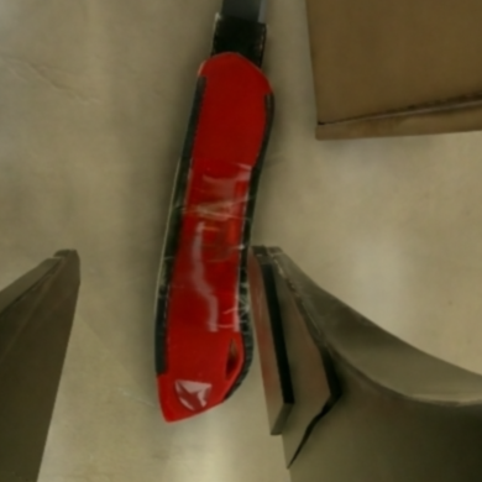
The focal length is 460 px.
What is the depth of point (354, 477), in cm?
6.7
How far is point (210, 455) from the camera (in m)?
0.20
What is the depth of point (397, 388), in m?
0.06
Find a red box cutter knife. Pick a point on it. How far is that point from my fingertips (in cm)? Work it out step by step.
Where the fingertips would meet: at (164, 239), depth: about 14.2 cm
Red box cutter knife: at (195, 274), depth: about 17.7 cm
Ahead = object depth - fingertip depth = 17.7 - 14.2 = 3.5 cm
Right of the fingertips: about 0.9 cm
Down from the fingertips: about 1.7 cm
Straight-line distance = sqrt(ahead^2 + right^2 + down^2) = sqrt(3.5^2 + 0.9^2 + 1.7^2) = 4.0 cm
